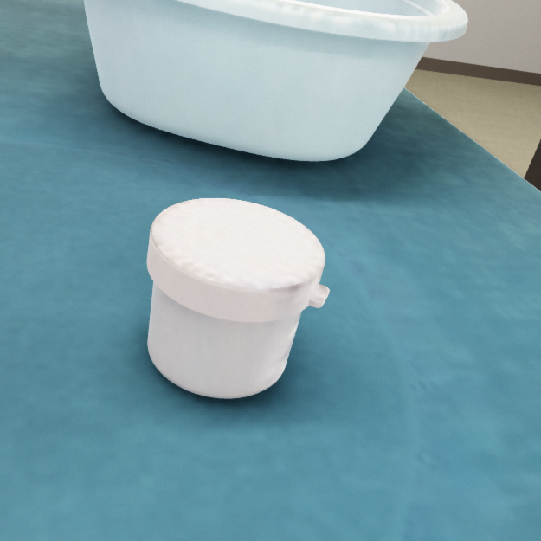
[INFO] estimated 3D distance, the spot at pixel <213, 174> to the spot at pixel <432, 235>: 12.1 cm
[INFO] the spot at pixel <263, 389> observed depth: 21.6 cm
[INFO] proximity winner the spot at pixel <34, 429> vs the spot at pixel <338, 177>: The spot at pixel <34, 429>
[INFO] the spot at pixel <213, 174> depth value: 35.8 cm
[INFO] the spot at pixel <34, 429> to the spot at pixel <145, 462> dist: 3.3 cm
[INFO] distance camera to the spot at pixel <145, 462>: 18.5 cm
